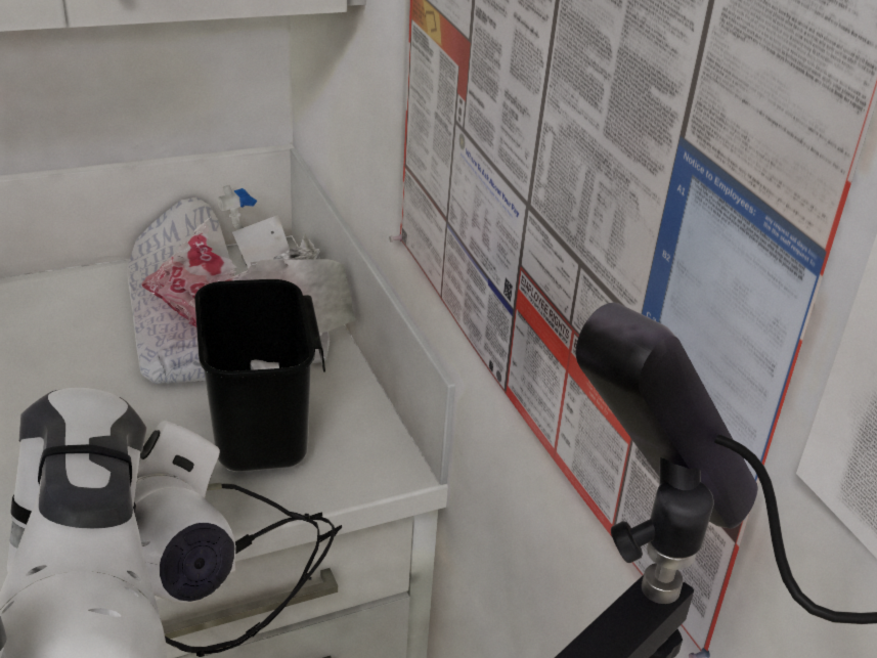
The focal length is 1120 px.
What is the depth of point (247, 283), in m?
1.371
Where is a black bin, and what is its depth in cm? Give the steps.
Pixel: (265, 366)
Edge pixels: (254, 279), (271, 469)
Size in the image = √((271 − 254)² + (469 − 279)²) = 191 px
Physical size ≈ 23.7 cm
Depth = focal length × physical size / size in the image = 1120 × 23.7 / 191 = 139.0 cm
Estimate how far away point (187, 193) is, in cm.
165.9
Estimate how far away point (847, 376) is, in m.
0.662
